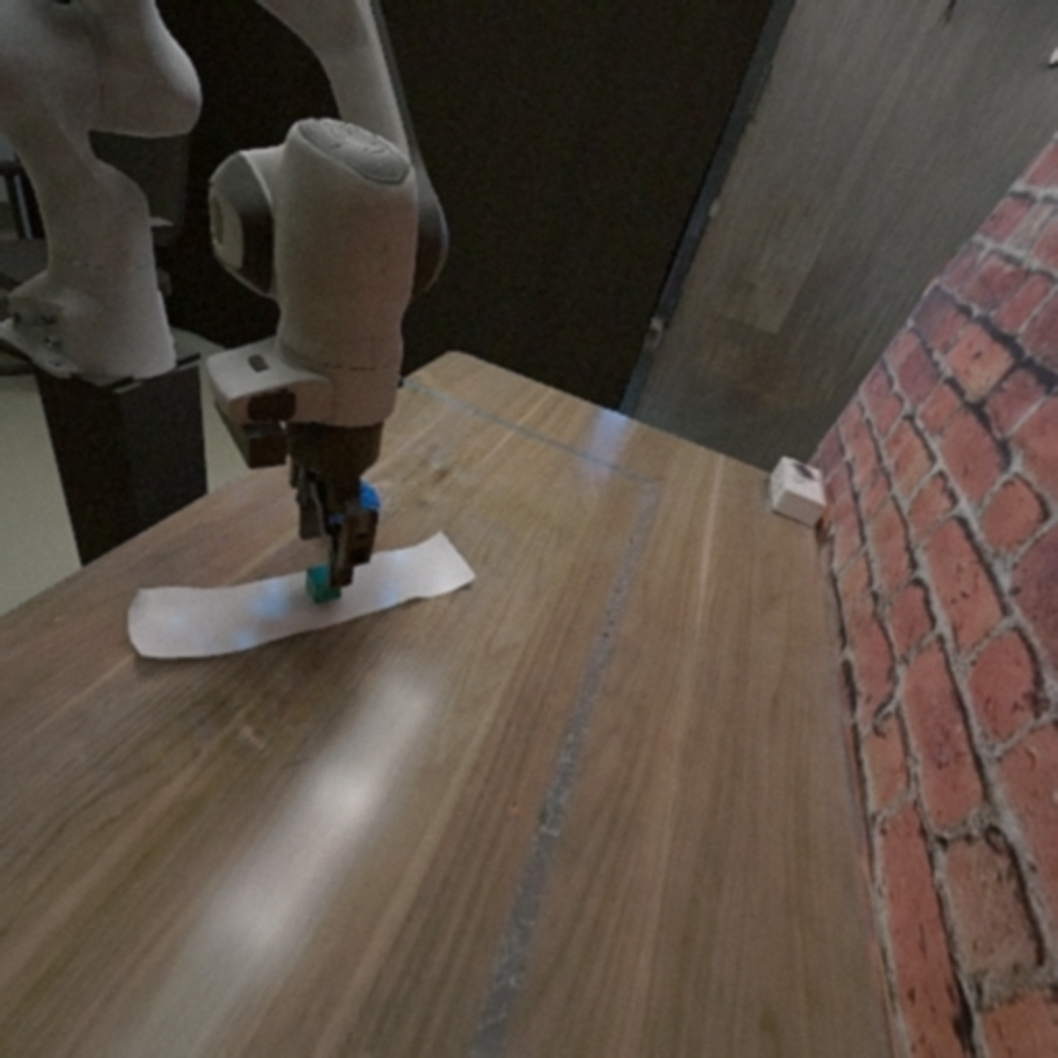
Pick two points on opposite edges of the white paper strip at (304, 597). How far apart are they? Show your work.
Real size: about 31.7 cm
Opposite edges: (128, 631), (468, 566)
Size in the image = sqrt((468 - 128)^2 + (631 - 566)^2) = 346 px
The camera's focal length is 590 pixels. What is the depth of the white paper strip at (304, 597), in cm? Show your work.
Depth = focal length * real size / size in the image = 590 * 31.7 / 346 = 54.1 cm
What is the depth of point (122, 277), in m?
0.744
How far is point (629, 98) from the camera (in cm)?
183.1
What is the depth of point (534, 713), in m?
0.544
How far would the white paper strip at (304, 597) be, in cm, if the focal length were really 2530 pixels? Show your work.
Depth = focal length * real size / size in the image = 2530 * 31.7 / 346 = 231.8 cm
